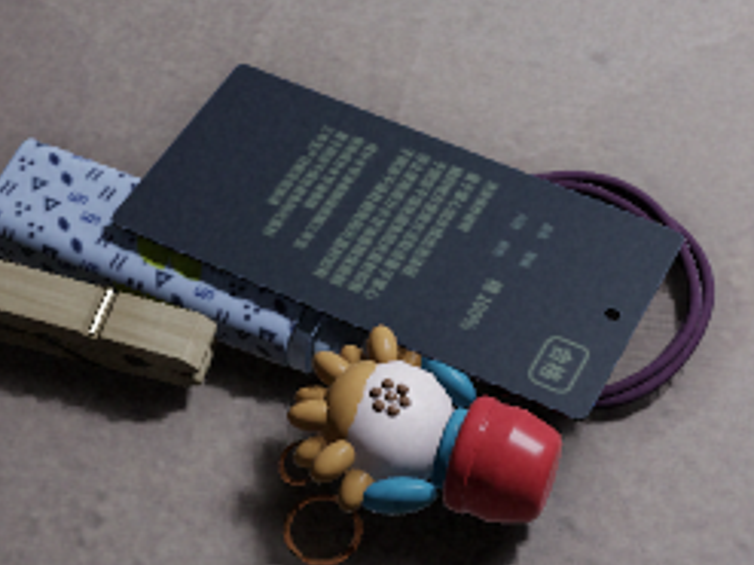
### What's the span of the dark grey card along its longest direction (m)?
0.097

